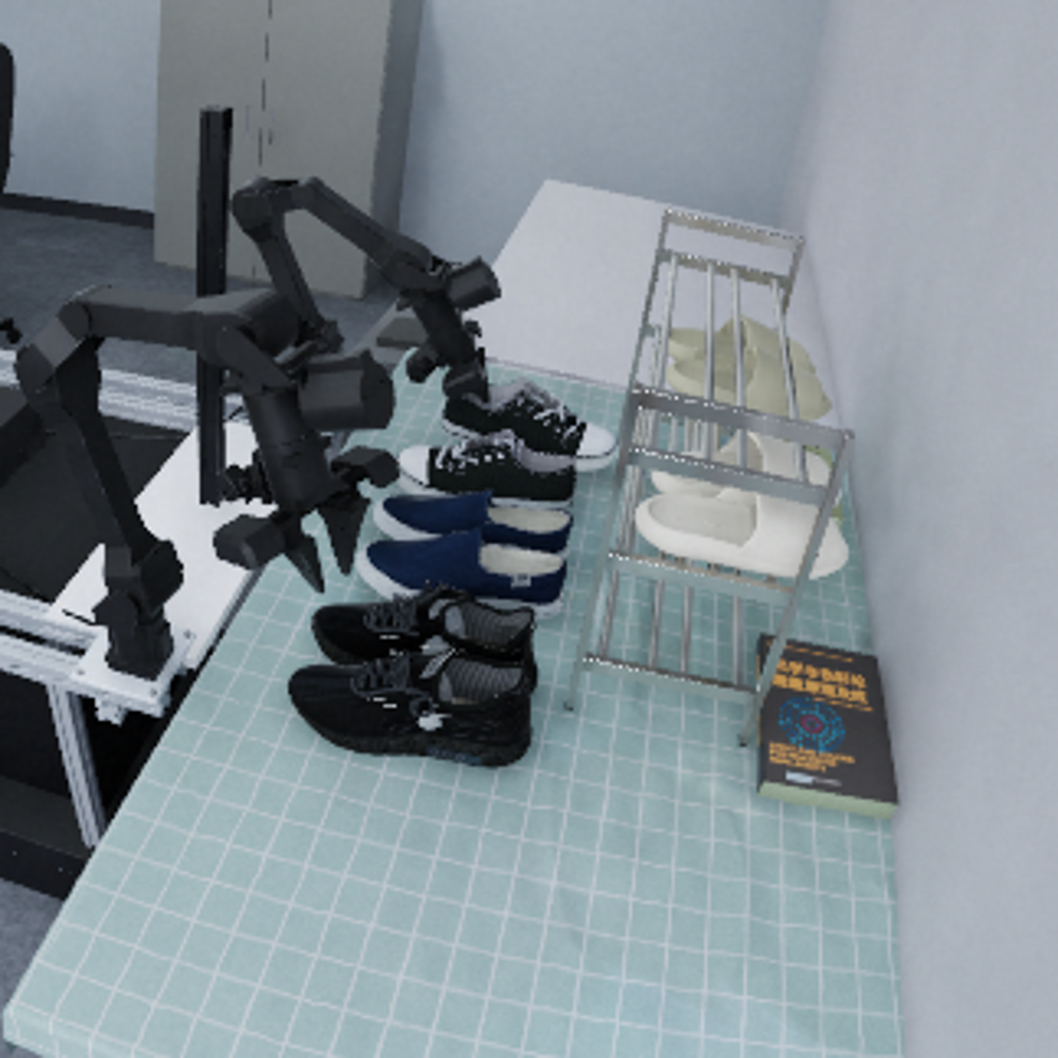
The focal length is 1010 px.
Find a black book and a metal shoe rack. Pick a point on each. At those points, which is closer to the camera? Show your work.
Black book: at (836, 725), depth ≈ 113.4 cm
Metal shoe rack: at (735, 420), depth ≈ 93.1 cm
Compare the depths: 93.1 < 113.4
Closer: metal shoe rack
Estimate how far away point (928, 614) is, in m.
1.116
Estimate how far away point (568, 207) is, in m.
2.775
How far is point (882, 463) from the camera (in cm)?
148.7
